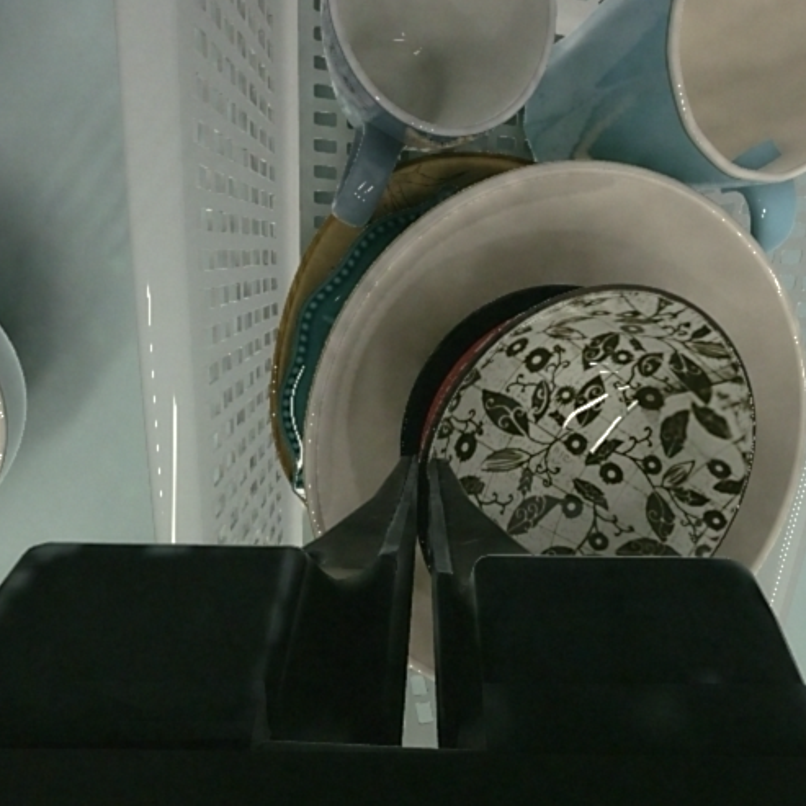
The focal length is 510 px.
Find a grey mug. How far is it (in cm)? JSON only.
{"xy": [417, 49], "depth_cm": 22.2}
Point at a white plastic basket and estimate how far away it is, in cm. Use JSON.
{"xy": [154, 154], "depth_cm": 12.5}
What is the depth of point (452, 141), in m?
0.164
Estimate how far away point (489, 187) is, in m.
0.151
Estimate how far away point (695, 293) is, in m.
0.210
